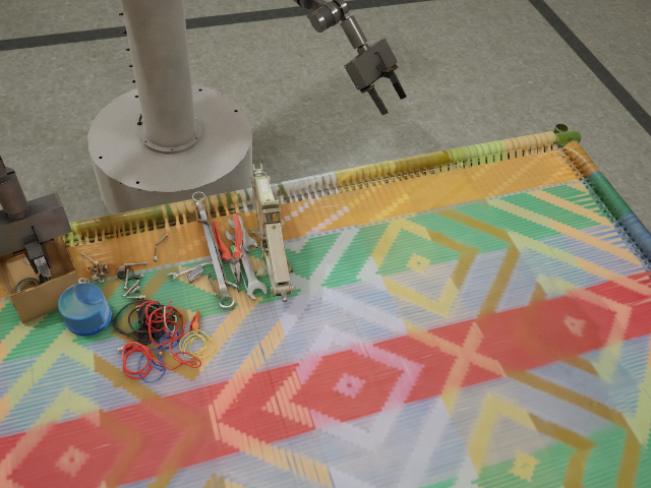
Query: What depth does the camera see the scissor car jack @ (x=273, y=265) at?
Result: 144 cm
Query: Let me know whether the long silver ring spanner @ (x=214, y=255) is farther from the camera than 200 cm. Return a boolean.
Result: False
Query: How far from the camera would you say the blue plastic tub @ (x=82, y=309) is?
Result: 137 cm
